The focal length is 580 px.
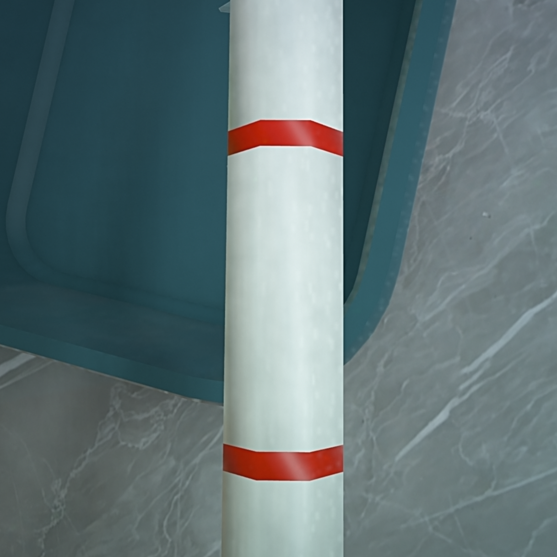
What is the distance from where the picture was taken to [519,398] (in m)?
0.210

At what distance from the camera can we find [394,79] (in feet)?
0.734

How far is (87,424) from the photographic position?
0.254 metres

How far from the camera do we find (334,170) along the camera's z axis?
0.293 feet

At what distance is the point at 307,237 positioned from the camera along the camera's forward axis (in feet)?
0.278

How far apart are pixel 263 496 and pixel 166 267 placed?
17.5 cm

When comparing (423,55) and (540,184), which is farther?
(540,184)

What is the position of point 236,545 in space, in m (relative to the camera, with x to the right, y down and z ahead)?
(-0.006, 0.038, 0.084)

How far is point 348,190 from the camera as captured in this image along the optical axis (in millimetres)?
229

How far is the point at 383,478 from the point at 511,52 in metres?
0.168

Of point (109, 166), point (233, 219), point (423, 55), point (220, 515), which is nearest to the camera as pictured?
point (233, 219)

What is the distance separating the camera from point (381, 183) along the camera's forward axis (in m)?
0.180

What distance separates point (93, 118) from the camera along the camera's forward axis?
0.262 m

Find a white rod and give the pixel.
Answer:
(269, 145)

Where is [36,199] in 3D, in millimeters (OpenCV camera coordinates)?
(-111, -36, 267)

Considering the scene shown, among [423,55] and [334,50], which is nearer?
[334,50]

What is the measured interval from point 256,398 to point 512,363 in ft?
0.512

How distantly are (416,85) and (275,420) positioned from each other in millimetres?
111
